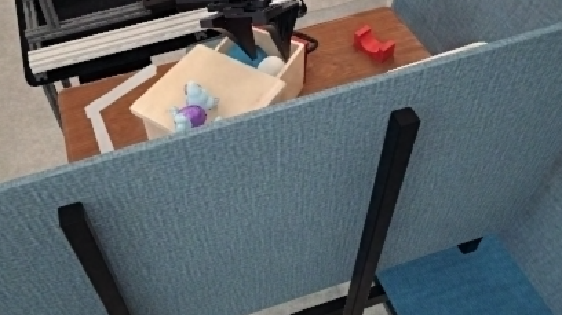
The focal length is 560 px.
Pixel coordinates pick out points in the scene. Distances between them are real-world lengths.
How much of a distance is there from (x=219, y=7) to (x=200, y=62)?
98 mm

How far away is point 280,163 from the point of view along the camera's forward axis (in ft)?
1.727

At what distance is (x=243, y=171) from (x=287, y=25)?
0.302m

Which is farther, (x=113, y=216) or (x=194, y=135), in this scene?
(x=113, y=216)

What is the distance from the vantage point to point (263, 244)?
2.082ft

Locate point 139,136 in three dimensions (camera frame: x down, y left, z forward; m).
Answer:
(-0.030, 0.208, 0.811)

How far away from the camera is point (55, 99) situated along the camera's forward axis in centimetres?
100.5

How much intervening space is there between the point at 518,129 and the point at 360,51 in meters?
0.343

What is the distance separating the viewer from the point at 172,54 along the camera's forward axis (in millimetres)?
1894

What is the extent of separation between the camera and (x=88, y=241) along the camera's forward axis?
1.556ft

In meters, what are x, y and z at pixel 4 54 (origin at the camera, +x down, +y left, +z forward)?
(-0.363, 0.974, 1.891)

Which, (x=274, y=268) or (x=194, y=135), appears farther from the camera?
(x=274, y=268)

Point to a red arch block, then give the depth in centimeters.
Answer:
[379,50], 89.2 centimeters

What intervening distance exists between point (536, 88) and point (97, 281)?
1.553ft

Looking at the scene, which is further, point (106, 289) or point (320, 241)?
point (320, 241)

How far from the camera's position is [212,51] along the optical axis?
2.547 feet

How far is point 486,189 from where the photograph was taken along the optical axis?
73.2 cm

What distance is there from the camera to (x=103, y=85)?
2.870 feet
